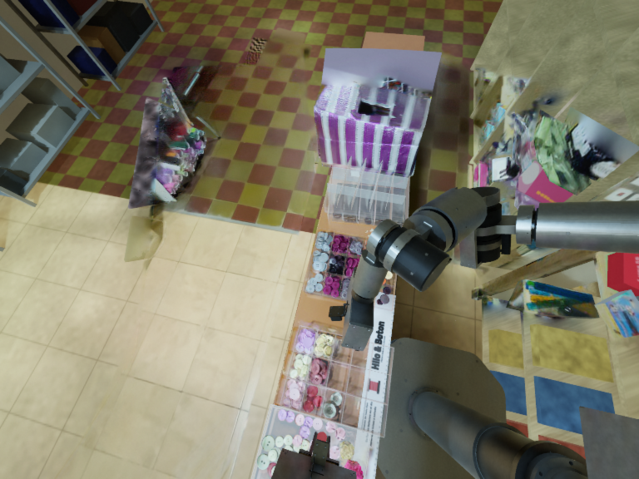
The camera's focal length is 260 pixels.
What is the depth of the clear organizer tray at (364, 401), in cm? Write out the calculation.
Physical size ≈ 24.9 cm
Edge pixels: (288, 368), (389, 392)
Size in pixels = √((389 − 288)² + (392 − 368)²) = 104 px
Depth = focal length × physical size / size in pixels = 260 × 24.9 / 104 = 62.2 cm
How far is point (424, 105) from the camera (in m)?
0.71
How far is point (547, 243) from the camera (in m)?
0.45
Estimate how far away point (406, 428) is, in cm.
112.2
